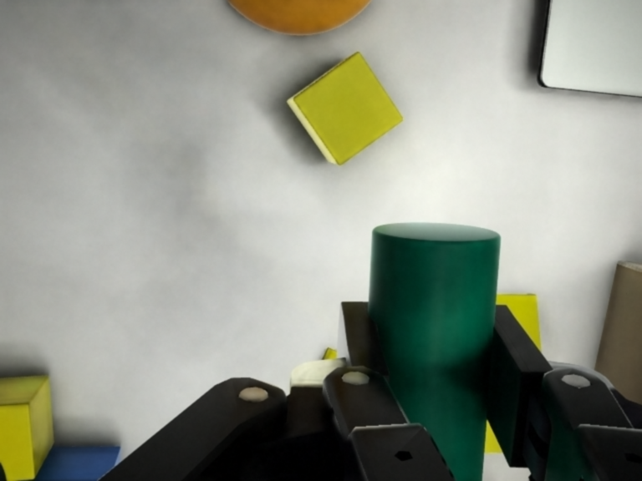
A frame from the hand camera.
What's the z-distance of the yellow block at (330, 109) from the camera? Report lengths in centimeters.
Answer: 25.1 centimeters
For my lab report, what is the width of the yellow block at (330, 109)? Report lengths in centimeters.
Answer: 3.4 centimeters
